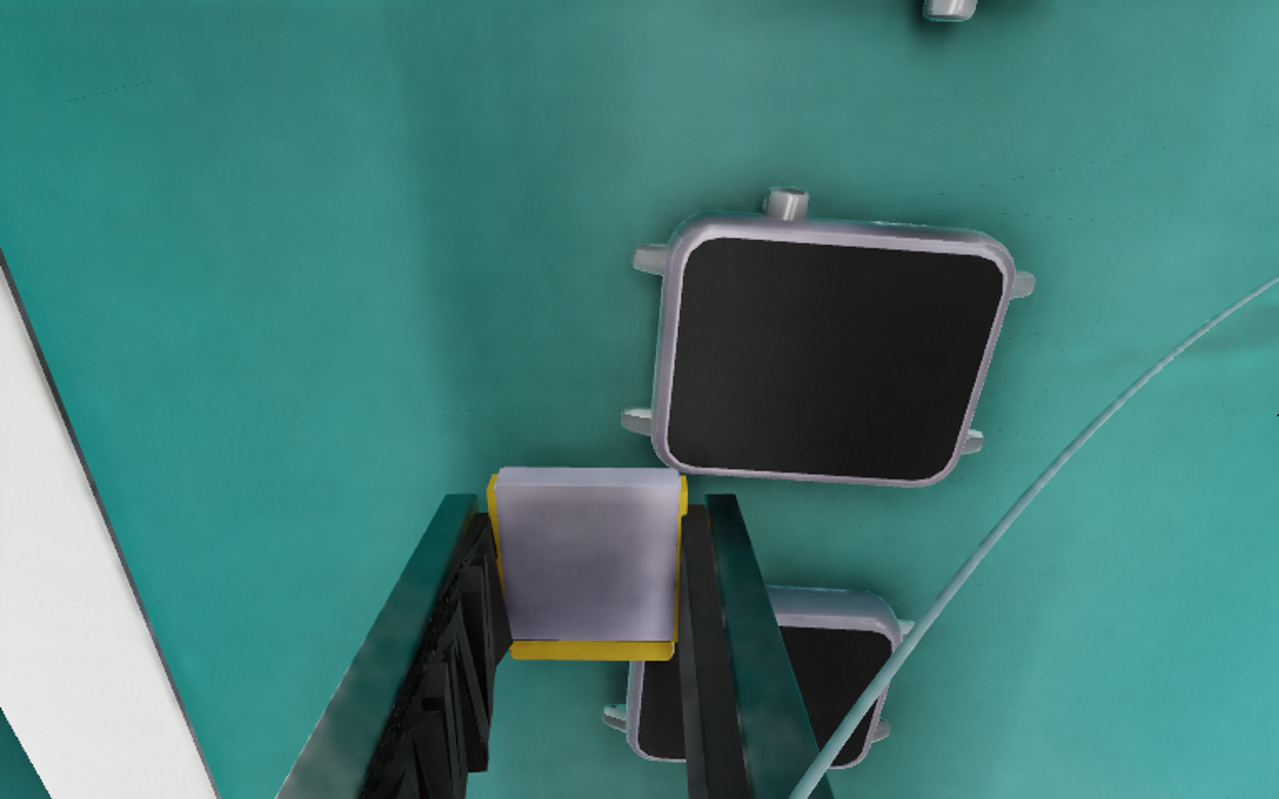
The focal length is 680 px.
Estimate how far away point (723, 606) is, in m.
0.066
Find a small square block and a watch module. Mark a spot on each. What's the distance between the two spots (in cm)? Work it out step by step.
Small square block: pixel (588, 533), depth ≈ 8.2 cm
Watch module: pixel (845, 322), depth ≈ 9.5 cm
Gap in the image plane ≈ 4.4 cm
Depth gap = 9.5 - 8.2 = 1.3 cm
Distance = √(gap in the image plane² + depth gap²) = √(4.4² + 1.3²) = 4.6 cm
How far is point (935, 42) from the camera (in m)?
0.089
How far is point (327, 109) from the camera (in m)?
0.093
